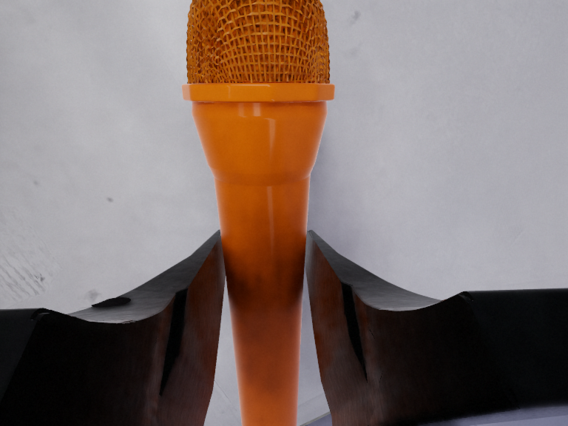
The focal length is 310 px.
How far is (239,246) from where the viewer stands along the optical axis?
0.112 metres

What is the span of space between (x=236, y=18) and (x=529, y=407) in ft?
0.303

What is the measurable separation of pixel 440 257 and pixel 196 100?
0.719ft

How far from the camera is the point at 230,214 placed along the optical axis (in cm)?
10.9

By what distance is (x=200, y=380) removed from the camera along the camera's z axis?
94 mm

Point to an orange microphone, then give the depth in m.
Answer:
(250, 52), 0.083 m

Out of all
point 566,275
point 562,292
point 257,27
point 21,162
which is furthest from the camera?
point 566,275

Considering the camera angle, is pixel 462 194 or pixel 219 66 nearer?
pixel 219 66

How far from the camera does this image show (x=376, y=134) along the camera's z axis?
0.202 metres

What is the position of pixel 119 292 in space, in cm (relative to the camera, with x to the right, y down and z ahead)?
(-11.6, 5.6, 21.5)

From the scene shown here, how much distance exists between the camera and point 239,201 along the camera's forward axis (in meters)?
0.104

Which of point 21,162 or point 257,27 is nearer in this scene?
point 257,27

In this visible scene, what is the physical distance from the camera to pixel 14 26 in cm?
16.2

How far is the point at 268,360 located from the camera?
0.132 metres

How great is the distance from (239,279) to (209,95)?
6.7 cm

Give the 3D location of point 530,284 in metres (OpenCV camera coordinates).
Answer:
(0.207, 0.060, 0.256)

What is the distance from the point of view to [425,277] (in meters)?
0.242

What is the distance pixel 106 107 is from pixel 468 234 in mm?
263
